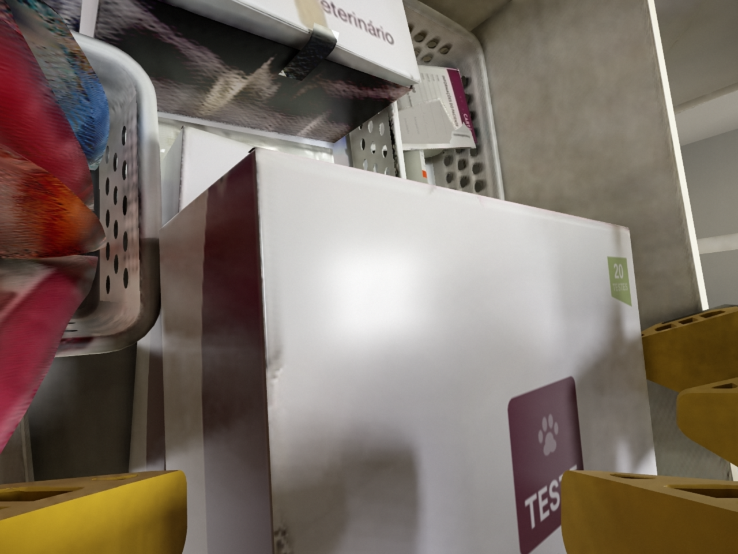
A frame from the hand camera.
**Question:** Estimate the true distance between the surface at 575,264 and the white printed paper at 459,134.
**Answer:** around 20.9 centimeters

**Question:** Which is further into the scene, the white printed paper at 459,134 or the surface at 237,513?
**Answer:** the white printed paper at 459,134

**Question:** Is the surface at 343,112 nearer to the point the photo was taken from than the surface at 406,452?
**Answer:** no

